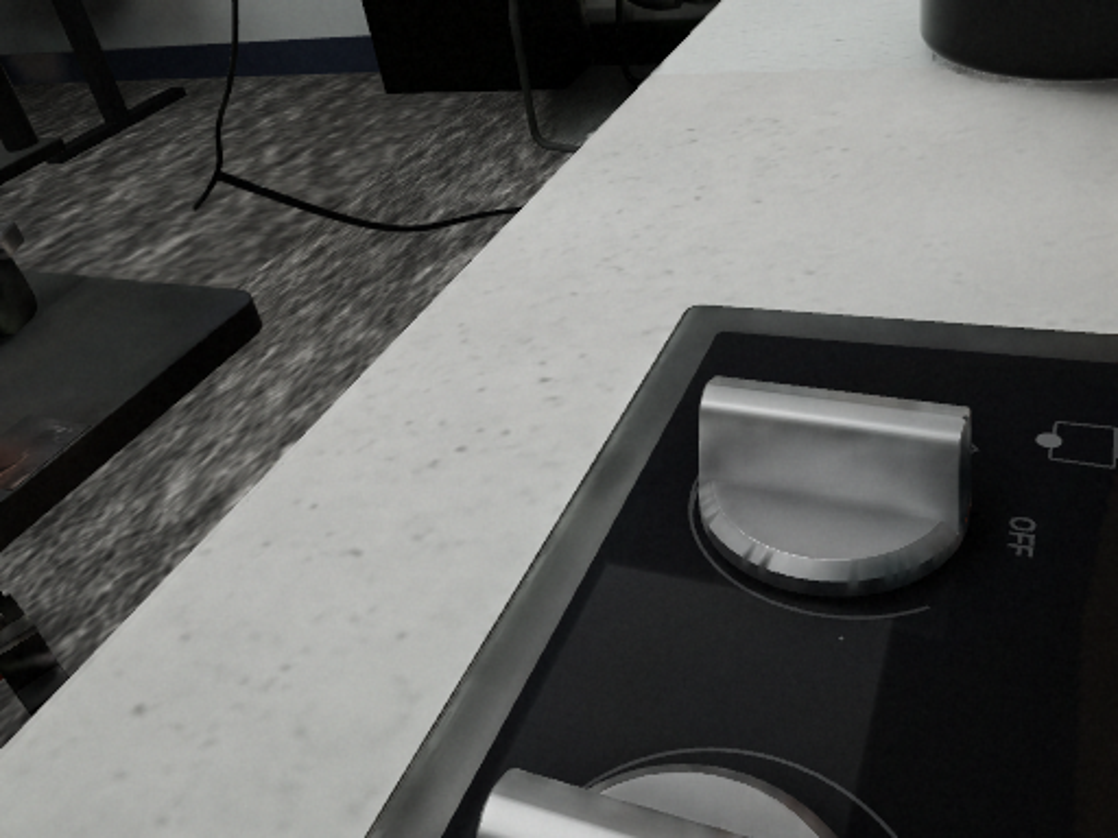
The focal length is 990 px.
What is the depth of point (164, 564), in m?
1.57
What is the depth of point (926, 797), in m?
0.12
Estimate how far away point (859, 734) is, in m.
0.13
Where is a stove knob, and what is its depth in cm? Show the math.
Position in the image: (891, 476)
Edge pixels: (699, 477), (969, 510)
Apparent span = √((969 - 699)² + (510 - 477)²) = 272 px
True span ≈ 4.1 cm
Distance = focal length · true span / apparent span = 990 · 4.1 / 272 = 14.9 cm
